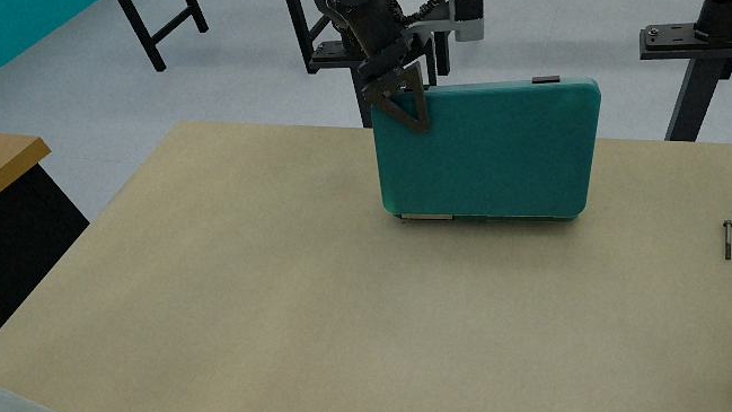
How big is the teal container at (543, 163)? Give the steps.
Actual size ≈ 24.7 cm
Opposite edges: (375, 148), (594, 148)
Apparent size = 594 - 375 = 219 px
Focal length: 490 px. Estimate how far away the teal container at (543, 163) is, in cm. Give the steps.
Depth = focal length * actual size / apparent size = 490 * 24.7 / 219 = 55.3 cm
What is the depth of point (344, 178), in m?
0.79
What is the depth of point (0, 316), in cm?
114.1
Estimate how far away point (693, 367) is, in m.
0.48
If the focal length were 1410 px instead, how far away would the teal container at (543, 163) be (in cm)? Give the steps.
Depth = focal length * actual size / apparent size = 1410 * 24.7 / 219 = 159.0 cm
